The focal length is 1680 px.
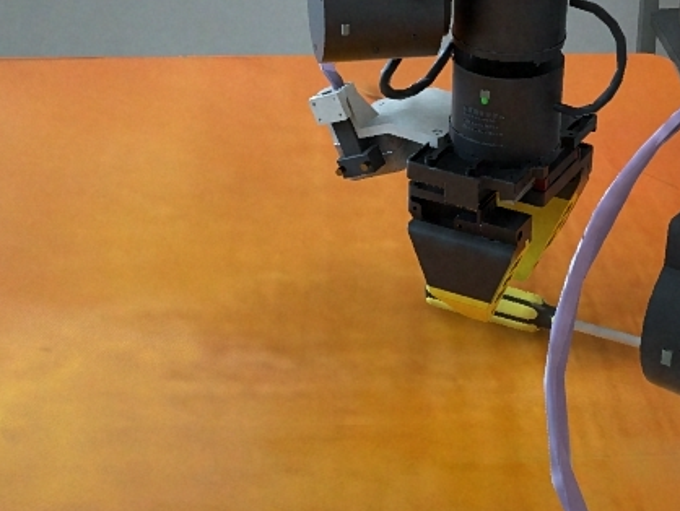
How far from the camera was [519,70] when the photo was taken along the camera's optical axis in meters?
0.836

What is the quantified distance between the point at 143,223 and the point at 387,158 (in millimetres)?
198

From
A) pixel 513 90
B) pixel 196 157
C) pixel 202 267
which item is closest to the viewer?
pixel 513 90

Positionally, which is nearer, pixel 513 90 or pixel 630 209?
pixel 513 90

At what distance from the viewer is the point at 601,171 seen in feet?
3.575

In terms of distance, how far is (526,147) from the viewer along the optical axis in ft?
2.777

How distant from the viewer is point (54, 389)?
0.882 metres

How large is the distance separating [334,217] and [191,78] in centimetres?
23.9

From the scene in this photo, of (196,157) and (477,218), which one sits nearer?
(477,218)

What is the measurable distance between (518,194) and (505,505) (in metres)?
0.155

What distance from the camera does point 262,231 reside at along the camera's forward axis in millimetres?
1024

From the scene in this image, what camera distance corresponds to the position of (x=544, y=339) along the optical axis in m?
0.915

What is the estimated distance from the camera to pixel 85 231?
102.7 centimetres

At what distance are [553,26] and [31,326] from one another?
33.3cm

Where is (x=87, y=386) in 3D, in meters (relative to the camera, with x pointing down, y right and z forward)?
(0.068, -0.131, 0.884)

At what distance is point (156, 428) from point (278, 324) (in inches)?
4.40

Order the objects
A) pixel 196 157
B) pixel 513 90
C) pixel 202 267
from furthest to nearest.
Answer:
pixel 196 157 > pixel 202 267 > pixel 513 90

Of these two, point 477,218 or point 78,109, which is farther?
point 78,109

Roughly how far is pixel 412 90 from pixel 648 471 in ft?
0.761

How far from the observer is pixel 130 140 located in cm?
113.7

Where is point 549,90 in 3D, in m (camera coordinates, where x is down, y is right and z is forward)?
(-0.083, 0.104, 0.837)

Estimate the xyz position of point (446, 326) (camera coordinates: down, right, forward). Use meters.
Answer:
(0.039, 0.059, 0.928)

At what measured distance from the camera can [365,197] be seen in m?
1.061
